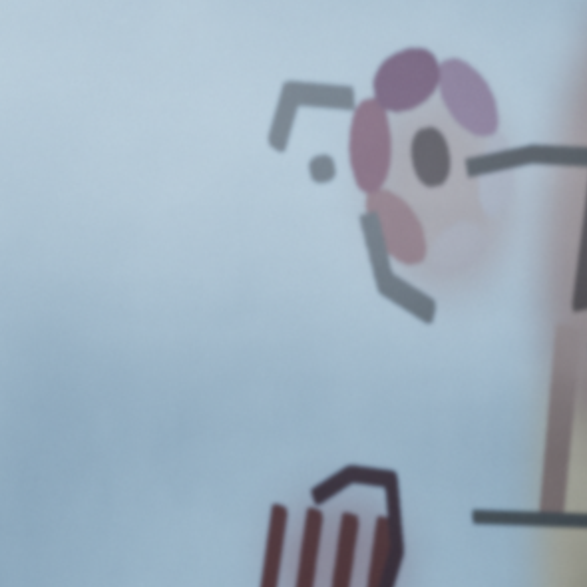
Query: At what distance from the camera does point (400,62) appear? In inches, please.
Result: Its depth is about 5.7 inches.
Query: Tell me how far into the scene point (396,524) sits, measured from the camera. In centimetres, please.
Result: Roughly 15.0 centimetres from the viewpoint.
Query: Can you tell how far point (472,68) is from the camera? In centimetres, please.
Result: I'd say 14.5 centimetres.
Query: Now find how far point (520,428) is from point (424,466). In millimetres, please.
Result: Around 11 millimetres, point to point.
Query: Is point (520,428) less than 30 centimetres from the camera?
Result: Yes.
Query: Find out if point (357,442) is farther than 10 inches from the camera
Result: No.
